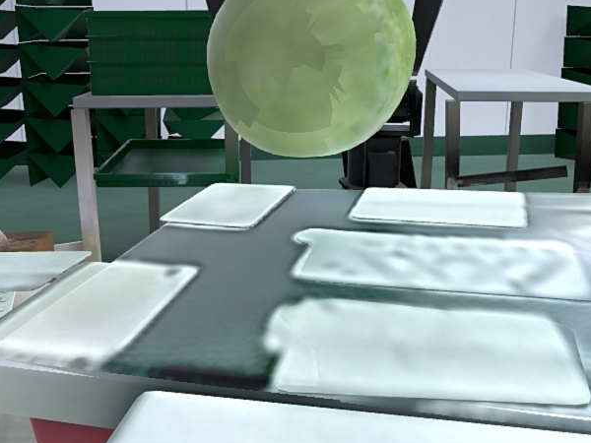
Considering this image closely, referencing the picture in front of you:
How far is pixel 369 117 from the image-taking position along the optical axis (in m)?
0.210

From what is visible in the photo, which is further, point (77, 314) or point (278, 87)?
point (77, 314)

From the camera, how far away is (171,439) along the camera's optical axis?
0.545 feet

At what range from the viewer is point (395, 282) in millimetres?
256

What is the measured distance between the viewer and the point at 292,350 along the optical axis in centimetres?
20.7

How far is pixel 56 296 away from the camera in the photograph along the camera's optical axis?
0.250 meters

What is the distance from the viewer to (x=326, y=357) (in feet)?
0.666

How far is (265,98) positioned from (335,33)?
0.087ft

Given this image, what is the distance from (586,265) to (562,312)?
45 mm

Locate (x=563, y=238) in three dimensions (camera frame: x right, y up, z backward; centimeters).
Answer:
(11.0, -0.7, -29.8)

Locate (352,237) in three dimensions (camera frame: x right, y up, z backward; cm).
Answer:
(2.4, -0.7, -30.5)

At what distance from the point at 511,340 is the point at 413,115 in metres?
0.541

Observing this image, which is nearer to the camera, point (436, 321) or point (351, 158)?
point (436, 321)

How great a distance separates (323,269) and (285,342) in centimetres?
6.2

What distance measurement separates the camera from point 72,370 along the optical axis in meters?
0.199

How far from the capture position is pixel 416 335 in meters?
0.216

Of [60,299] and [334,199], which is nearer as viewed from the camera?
[60,299]
